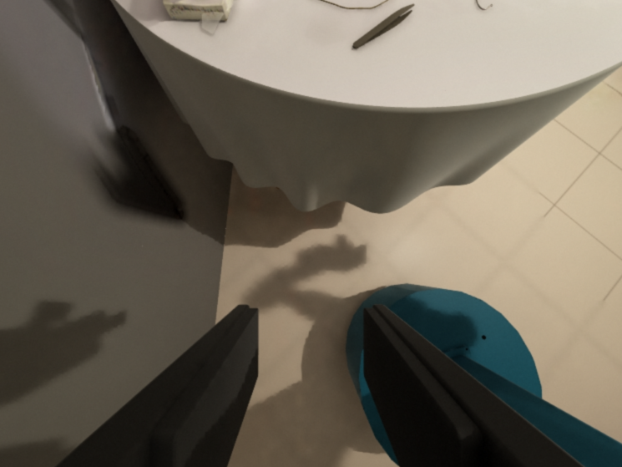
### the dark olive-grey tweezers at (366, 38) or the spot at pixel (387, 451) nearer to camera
the dark olive-grey tweezers at (366, 38)

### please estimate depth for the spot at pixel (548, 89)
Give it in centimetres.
about 22 cm

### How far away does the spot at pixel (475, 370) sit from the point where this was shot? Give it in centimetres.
about 54 cm

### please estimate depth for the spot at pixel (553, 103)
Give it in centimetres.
about 26 cm

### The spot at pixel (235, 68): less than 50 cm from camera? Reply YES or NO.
YES

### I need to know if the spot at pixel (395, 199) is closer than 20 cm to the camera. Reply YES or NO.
NO

